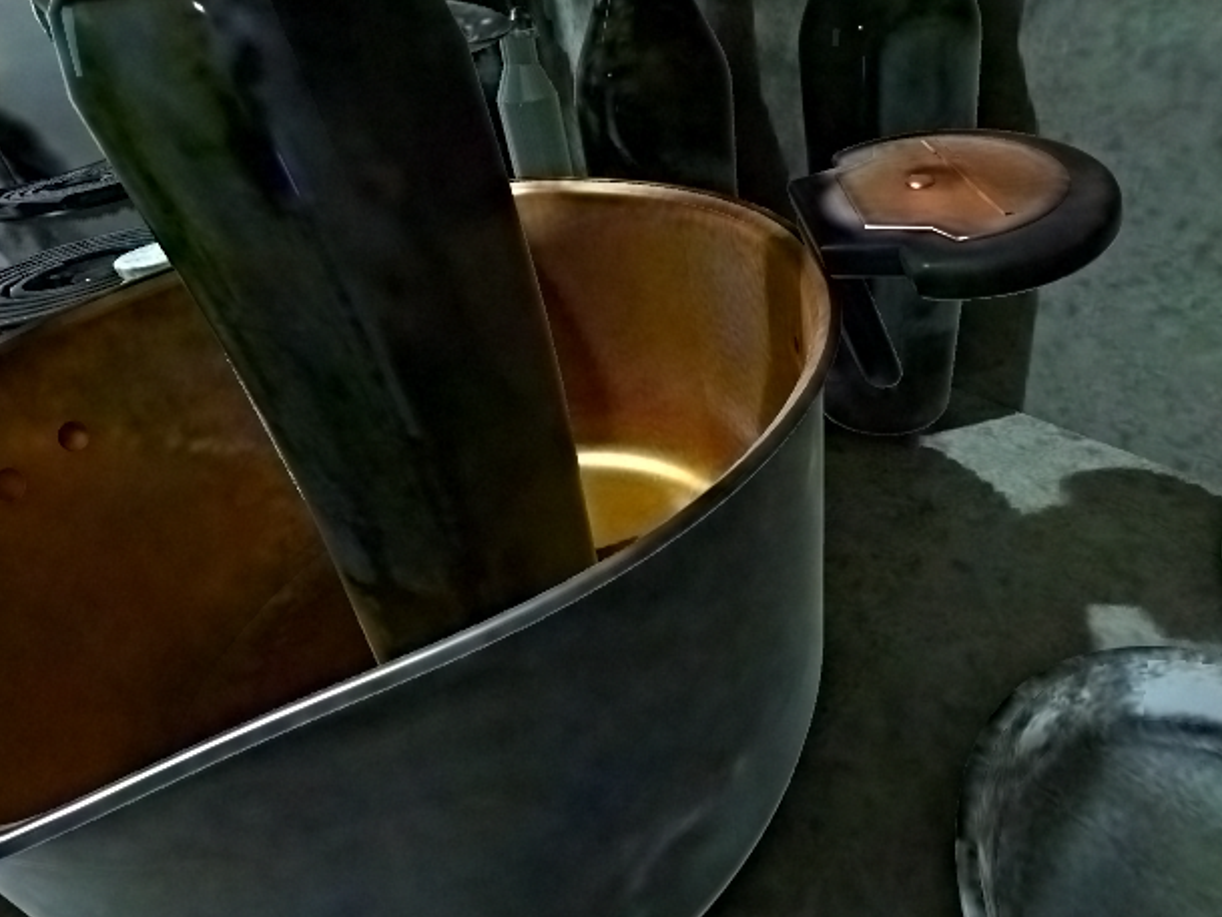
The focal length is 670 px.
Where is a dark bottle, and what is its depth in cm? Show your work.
Pixel: (657, 89)
Endpoints: (580, 50), (720, 43)
Size in pixels = √((720 - 580)² + (50 - 43)²) = 140 px
Real size ≈ 6.8 cm
Depth = focal length · real size / size in pixels = 670 · 6.8 / 140 = 32.5 cm
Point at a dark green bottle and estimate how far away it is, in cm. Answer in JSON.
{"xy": [318, 179], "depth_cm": 11.8}
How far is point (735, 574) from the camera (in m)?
0.12
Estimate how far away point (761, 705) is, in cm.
14.3
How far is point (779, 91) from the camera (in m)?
0.35
